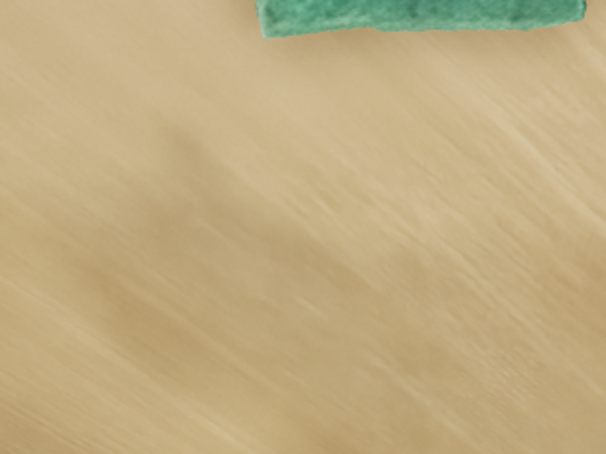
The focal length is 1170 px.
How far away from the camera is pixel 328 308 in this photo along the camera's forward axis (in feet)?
0.965

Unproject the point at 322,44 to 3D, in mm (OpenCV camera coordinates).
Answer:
(4, -38, 241)

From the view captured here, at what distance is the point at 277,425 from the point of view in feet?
1.077

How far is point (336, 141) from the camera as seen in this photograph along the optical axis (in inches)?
10.14

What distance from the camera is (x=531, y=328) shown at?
0.293 meters

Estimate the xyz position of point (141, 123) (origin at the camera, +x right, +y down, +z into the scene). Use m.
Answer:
(-0.035, -0.023, 0.259)

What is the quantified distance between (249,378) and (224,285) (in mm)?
35

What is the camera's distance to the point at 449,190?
0.264 m

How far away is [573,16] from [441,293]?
0.311 feet

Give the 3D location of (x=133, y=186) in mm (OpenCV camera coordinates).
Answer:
(-39, -9, 272)

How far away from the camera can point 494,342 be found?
297mm

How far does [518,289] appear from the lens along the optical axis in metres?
0.284

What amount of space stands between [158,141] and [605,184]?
0.100 m

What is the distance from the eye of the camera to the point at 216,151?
0.862ft

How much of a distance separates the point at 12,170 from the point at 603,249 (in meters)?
0.138

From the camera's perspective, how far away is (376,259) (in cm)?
28.1

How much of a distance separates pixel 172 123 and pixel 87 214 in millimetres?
36

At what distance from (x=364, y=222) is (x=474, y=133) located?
1.44 inches
